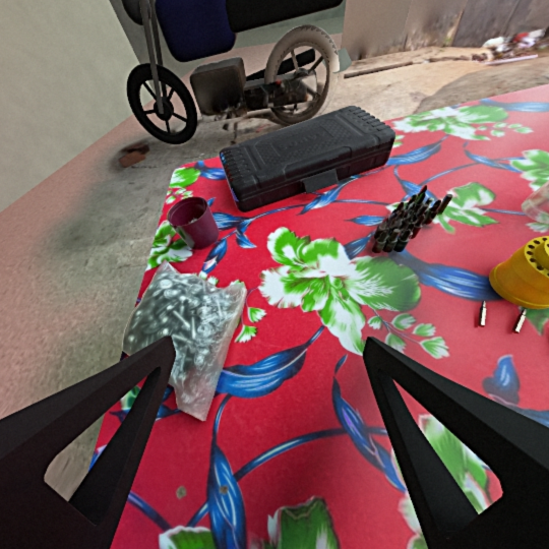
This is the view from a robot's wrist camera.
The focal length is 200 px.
In camera coordinates, the yellow tiered screwdriver bit holder seen at (538, 284) has a depth of 17.9 cm.
The actual distance between the black plastic tool case seen at (337, 145) and the yellow tiered screwdriver bit holder seen at (538, 284) is close to 25.7 cm.
From the lens, the black plastic tool case seen at (337, 145) is about 29.7 cm away.
Out of the spot at (121, 368) and the spot at (23, 456), closest to the camera is the spot at (23, 456).
The spot at (236, 309) appears at a camera distance of 21.4 cm.
